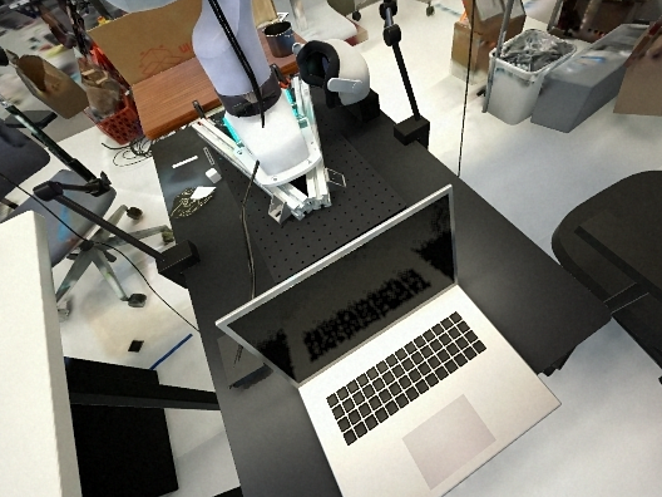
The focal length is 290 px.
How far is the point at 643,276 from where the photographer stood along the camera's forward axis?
482mm

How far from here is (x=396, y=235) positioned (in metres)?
0.347

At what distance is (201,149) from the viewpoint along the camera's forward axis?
33.18 inches

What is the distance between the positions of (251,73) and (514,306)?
0.586m

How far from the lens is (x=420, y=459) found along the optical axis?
0.381m

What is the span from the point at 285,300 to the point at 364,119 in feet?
1.880

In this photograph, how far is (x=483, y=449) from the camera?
0.369m

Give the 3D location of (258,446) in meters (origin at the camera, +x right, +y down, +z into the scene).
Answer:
(-0.103, 0.291, 0.450)

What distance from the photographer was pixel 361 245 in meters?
0.334

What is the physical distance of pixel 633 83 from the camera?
1.212m

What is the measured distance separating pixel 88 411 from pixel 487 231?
1280mm

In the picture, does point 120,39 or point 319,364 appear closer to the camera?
point 319,364

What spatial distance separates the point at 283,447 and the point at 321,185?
0.454m

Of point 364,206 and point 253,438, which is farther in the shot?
point 364,206

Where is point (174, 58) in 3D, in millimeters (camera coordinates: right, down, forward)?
(-560, -694, 1097)

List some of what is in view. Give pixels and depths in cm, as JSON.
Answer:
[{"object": "headset", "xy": [341, 78], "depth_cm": 61.3}, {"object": "laptop", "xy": [409, 349], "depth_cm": 44.7}]

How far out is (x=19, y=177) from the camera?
138.2 cm
